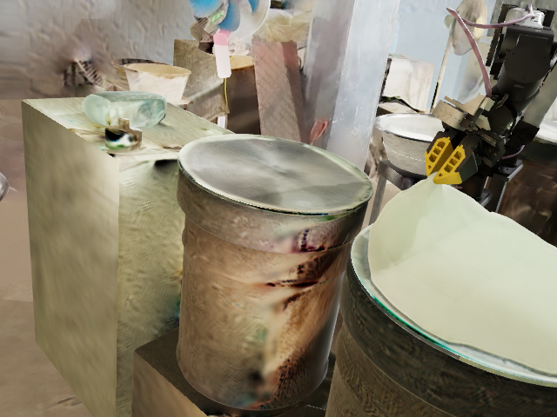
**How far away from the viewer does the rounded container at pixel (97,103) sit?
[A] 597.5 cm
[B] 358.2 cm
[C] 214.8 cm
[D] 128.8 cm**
D

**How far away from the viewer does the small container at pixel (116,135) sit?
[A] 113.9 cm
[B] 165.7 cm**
A

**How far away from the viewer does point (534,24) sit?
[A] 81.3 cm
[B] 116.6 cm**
A

